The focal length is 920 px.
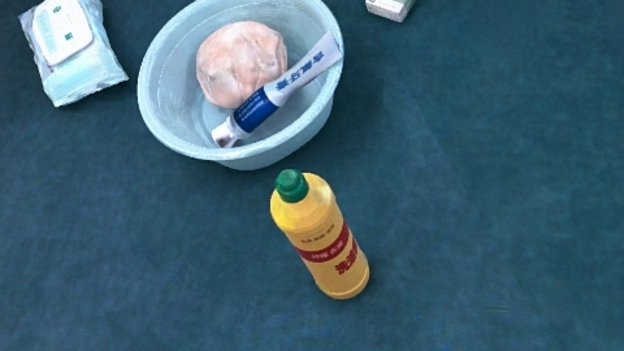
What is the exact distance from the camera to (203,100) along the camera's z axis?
3.998 feet

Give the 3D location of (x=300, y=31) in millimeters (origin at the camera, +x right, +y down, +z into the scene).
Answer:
(-14, -186, 1189)

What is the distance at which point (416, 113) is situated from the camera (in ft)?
3.697

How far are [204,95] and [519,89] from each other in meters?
0.411

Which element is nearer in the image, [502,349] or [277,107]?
[502,349]

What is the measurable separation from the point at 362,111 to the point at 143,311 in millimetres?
361

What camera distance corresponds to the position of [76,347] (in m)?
1.091

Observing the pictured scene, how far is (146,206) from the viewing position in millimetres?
1164

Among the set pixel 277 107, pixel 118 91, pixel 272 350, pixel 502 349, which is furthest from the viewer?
pixel 118 91

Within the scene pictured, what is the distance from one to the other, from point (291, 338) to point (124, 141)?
378 mm

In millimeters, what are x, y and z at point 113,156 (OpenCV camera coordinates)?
(-260, -25, 1216)

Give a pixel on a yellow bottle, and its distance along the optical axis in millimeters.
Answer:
(329, 245), 915 millimeters

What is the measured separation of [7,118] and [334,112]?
474 millimetres

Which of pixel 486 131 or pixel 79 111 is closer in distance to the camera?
pixel 486 131

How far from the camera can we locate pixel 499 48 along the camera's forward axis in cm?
114.2

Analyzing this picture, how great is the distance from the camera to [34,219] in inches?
47.22

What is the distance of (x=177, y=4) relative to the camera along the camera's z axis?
1320 millimetres

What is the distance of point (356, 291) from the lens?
3.344 feet

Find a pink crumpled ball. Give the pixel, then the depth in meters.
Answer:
(248, 61), 1.125 meters
